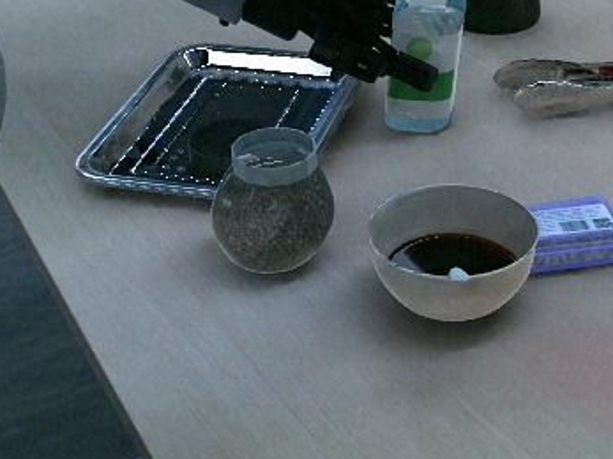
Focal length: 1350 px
What depth does the camera see the clear bottle at (421, 9) at? Give it in inches.
=> 43.0
At what distance from the camera does the coffee bowl at (410, 253) appear? Give it in inches.
=> 37.8
does the glass jar at (280, 165) sit further than 55 inches away from the lens
Yes or no?
=> No.
Determine whether the spot at pixel (534, 23) is located at a distance greater than 26 inches from the camera. Yes or no?
=> Yes.
Is the spot at pixel (48, 405) or is the spot at pixel (368, 11) the farther one from the camera?
=> spot at pixel (48, 405)
From this vantage point, how far off is the spot at pixel (525, 265)? Give it in inches.
=> 35.2
